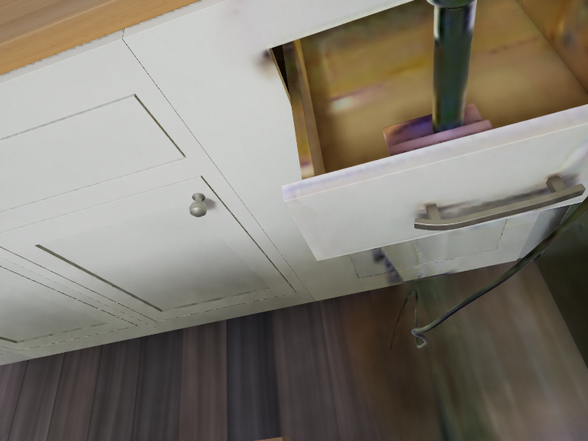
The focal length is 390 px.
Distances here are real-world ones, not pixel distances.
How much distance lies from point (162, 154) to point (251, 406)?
0.795 metres

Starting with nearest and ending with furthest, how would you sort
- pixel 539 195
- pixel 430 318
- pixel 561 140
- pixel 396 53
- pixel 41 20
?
pixel 561 140 → pixel 539 195 → pixel 41 20 → pixel 396 53 → pixel 430 318

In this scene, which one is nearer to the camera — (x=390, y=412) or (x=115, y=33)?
(x=115, y=33)

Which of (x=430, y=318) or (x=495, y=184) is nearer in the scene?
(x=495, y=184)

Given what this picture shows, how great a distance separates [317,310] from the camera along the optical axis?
1142 mm

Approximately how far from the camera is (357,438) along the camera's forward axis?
0.952 meters

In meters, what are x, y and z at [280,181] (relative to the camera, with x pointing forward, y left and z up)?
(0.627, 0.022, 0.064)

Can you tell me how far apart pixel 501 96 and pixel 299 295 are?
74.1 centimetres

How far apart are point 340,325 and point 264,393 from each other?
28.1 centimetres

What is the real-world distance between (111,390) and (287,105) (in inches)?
44.38

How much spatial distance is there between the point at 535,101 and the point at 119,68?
46.0 centimetres

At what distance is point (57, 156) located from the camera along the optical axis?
53.1 cm

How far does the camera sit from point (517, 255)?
0.982 meters

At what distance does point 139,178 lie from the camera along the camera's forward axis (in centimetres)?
58.7

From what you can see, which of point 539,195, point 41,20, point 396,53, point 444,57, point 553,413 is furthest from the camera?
point 553,413

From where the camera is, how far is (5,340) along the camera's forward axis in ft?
3.669

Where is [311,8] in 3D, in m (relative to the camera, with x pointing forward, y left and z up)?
(0.394, -0.018, 0.217)

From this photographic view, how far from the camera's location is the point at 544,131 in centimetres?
28.5

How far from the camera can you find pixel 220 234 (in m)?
0.748

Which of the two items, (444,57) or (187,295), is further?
(187,295)

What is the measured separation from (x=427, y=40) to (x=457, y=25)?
1.020ft

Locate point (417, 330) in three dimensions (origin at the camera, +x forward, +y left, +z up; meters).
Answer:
(0.451, -0.145, -0.128)

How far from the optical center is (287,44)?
0.443 metres
